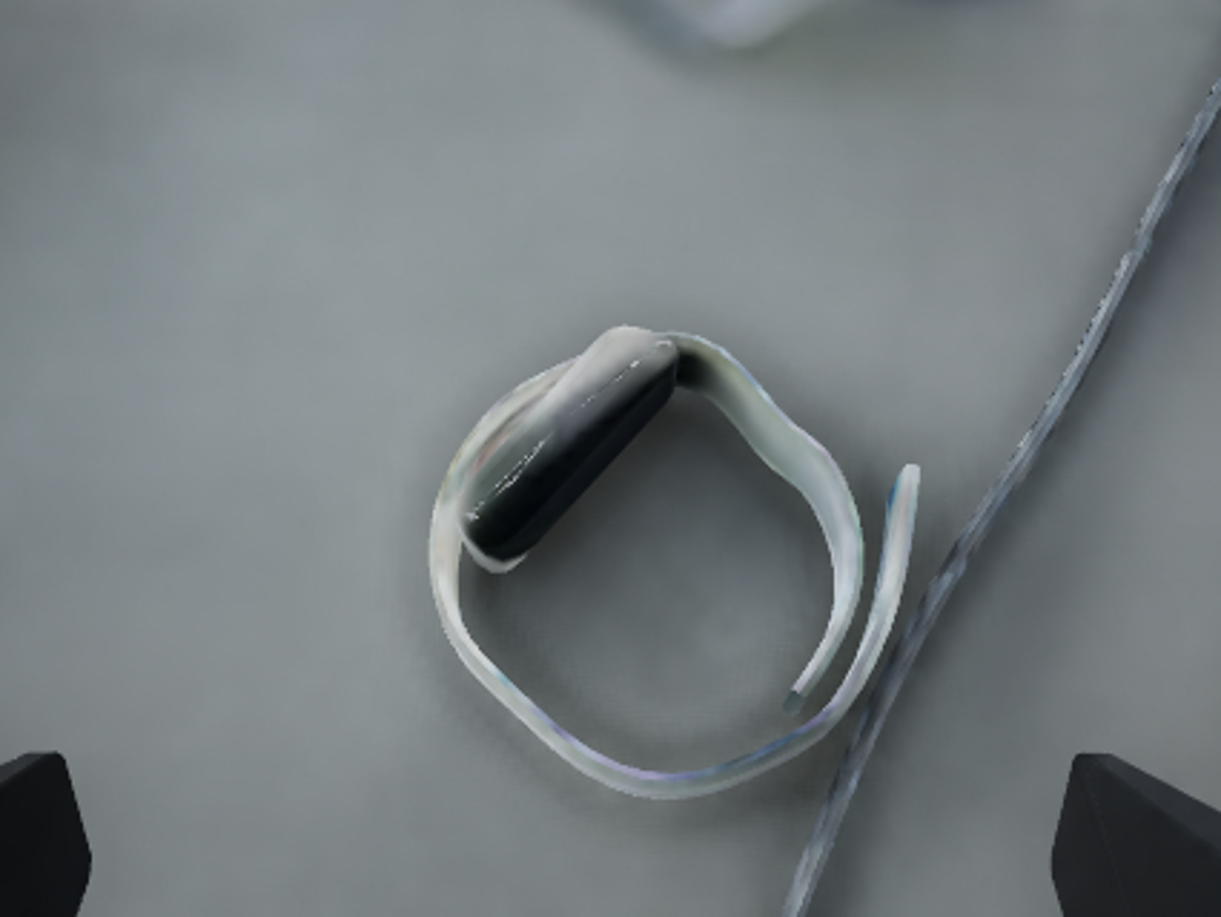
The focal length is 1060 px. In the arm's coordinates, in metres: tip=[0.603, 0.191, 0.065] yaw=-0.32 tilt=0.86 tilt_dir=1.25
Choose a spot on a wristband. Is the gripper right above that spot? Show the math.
Wristband: at (560, 414)
Going straight down, the gripper lands at: (587, 852)
Gap right in the image ~ -0.004 m
Gap up in the image ~ 0.060 m
Image right, in the arm's axes = (cos(yaw), sin(yaw)) = (cos(-0.32), sin(-0.32)) = (0.949, -0.315)
Image up, in the arm's axes = (-sin(yaw), cos(yaw)) = (0.315, 0.949)
Move = gap right * image right + gap up * image up = -0.004 * (0.949, -0.315) + 0.060 * (0.315, 0.949) = (0.015, 0.058) m
Goal = tip + move = (0.603, 0.191) + (0.015, 0.058) = (0.618, 0.249) m
Length of the move = sqrt(0.015**2 + 0.058**2) = 0.060 m
Lined up (within 0.02 m)? 0.060 >= 0.02, so no
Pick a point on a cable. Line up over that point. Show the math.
Cable: at (1202, 127)
Going straight down, the gripper lands at: (587, 852)
Gap right in the image ~ 0.114 m
Gap up in the image ~ 0.126 m
Image right, in the arm's axes = (cos(yaw), sin(yaw)) = (cos(-0.32), sin(-0.32)) = (0.949, -0.315)
Image up, in the arm's axes = (-sin(yaw), cos(yaw)) = (0.315, 0.949)
Move = gap right * image right + gap up * image up = 0.114 * (0.949, -0.315) + 0.126 * (0.315, 0.949) = (0.148, 0.084) m
Goal = tip + move = (0.603, 0.191) + (0.148, 0.084) = (0.751, 0.275) m
Length of the move = sqrt(0.148**2 + 0.084**2) = 0.170 m
Already lined up (within 0.02 m)? 0.170 >= 0.02, so no
